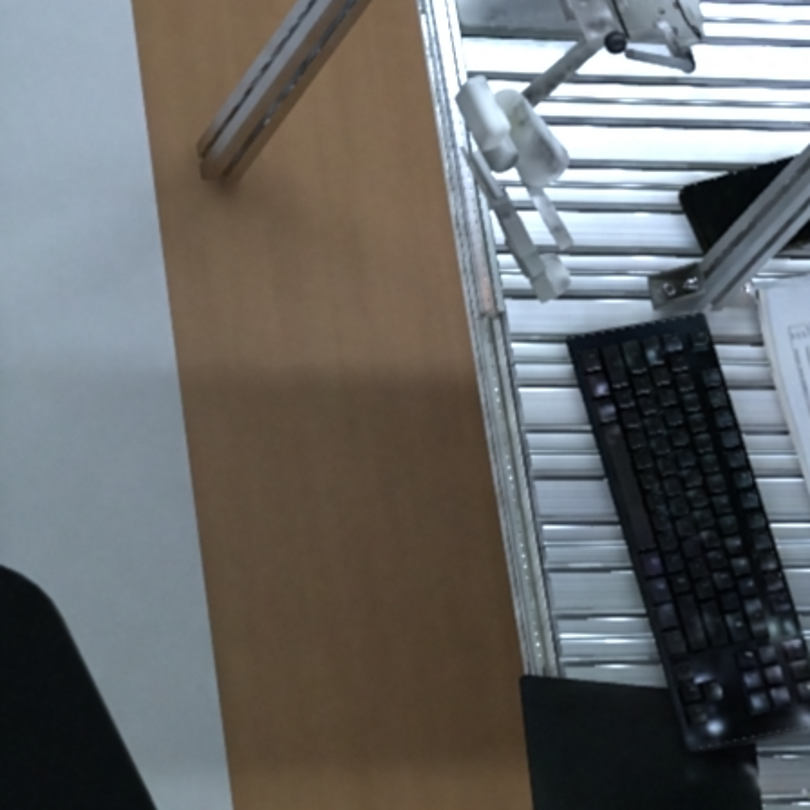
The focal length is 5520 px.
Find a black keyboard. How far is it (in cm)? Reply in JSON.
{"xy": [733, 568], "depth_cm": 443.5}
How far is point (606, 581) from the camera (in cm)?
441.5
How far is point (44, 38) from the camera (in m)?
5.287
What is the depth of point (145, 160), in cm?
527.4
